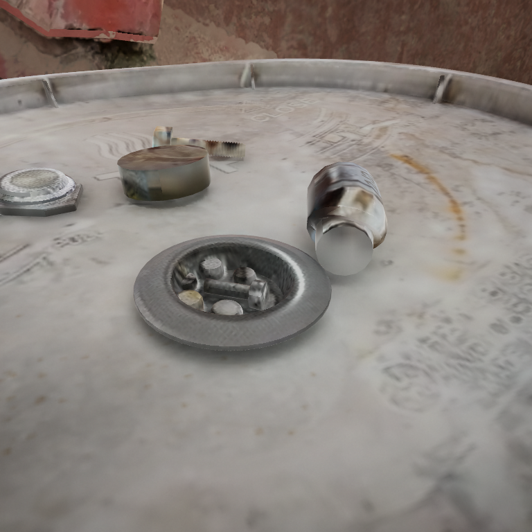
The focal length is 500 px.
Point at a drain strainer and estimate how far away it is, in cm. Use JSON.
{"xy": [191, 283], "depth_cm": 17.1}
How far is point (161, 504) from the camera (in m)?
0.108
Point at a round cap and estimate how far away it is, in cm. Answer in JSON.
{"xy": [177, 179], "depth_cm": 22.5}
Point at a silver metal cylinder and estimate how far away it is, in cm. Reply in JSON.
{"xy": [344, 235], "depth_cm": 16.9}
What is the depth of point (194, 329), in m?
0.143
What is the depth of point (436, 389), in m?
0.140
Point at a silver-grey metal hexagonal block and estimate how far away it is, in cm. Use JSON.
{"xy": [27, 199], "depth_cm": 21.8}
